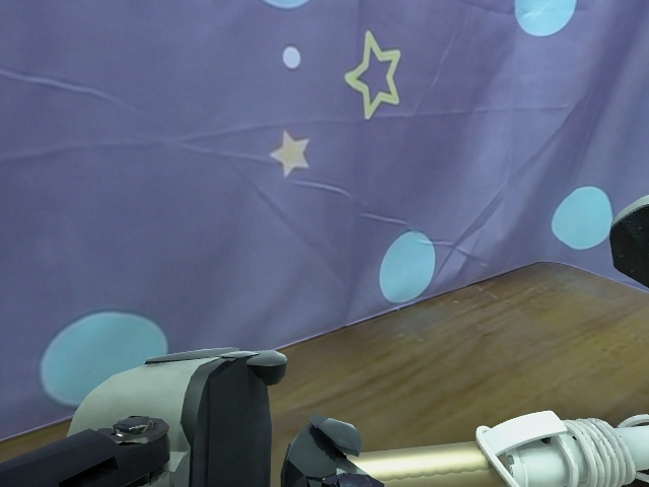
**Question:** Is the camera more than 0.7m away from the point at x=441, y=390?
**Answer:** No

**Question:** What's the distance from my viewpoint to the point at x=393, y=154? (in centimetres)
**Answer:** Roughly 38.0cm

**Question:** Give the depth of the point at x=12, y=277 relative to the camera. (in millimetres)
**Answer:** Roughly 251mm

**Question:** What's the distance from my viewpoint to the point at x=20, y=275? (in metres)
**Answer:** Roughly 0.253m

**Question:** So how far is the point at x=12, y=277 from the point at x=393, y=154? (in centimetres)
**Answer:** Roughly 32.0cm

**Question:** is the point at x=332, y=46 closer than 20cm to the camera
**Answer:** No

